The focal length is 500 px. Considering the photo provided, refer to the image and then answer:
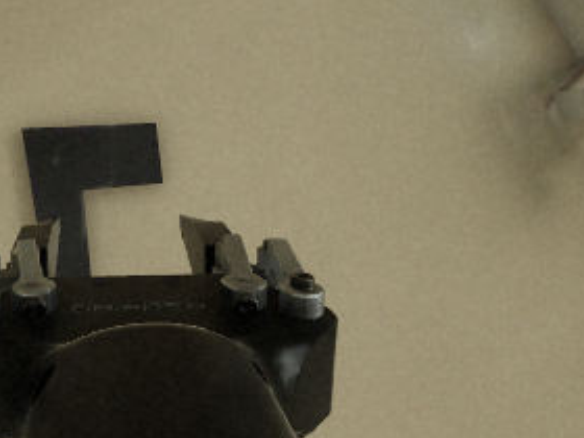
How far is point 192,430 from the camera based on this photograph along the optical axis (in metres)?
0.068

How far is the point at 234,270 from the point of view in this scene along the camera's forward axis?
13.6 centimetres

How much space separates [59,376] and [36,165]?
27.9 cm

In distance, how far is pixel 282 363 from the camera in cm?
11.6

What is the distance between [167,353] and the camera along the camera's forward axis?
8.4cm

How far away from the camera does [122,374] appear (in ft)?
0.253

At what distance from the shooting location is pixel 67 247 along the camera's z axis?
33.1cm

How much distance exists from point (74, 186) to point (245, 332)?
258 mm

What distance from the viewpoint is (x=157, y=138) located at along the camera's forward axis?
13.91 inches

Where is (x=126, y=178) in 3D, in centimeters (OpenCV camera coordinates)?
(-12.4, -2.7, 34.5)

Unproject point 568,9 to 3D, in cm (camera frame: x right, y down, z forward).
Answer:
(18.6, -16.7, 48.6)

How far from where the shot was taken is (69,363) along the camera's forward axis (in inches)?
3.30

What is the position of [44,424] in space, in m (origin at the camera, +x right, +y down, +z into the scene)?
(-0.039, 0.033, 0.074)

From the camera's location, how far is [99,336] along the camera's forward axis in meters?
0.088
